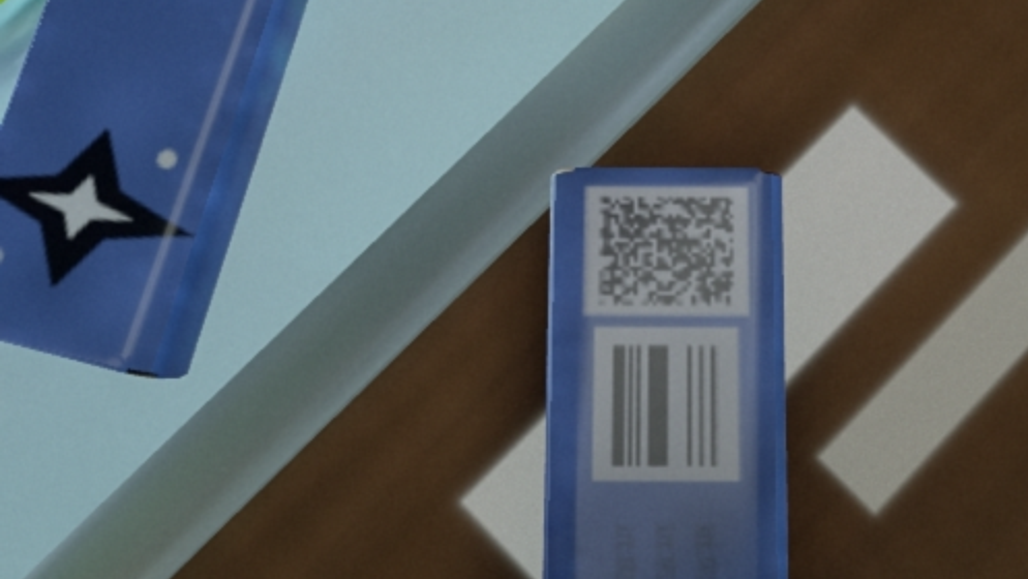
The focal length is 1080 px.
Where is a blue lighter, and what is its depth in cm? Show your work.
Location: (696, 445)
Edges: (544, 506), (788, 506)
Span in the image = 788 − 544 = 244 px
Real span ≈ 2.5 cm
Distance from the camera = focal length × real span / span in the image = 1080 × 2.5 / 244 = 11.1 cm
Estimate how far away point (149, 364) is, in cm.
11.0
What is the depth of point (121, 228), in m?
0.11
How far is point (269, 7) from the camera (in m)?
0.12
